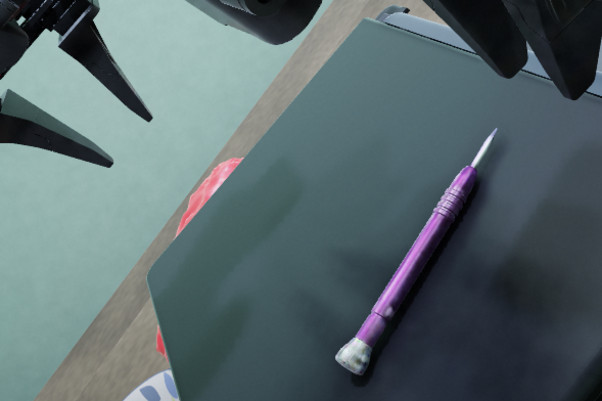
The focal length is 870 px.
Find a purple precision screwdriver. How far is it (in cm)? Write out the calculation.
Pixel: (361, 347)
Opposite edges: (346, 369), (477, 172)
Size in the image = √((477 - 346)² + (369 - 172)²) = 237 px
Real size ≈ 9.7 cm
Distance = focal length × real size / size in the image = 870 × 9.7 / 237 = 35.6 cm
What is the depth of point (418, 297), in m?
0.353
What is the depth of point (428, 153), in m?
0.422
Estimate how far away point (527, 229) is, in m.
0.331
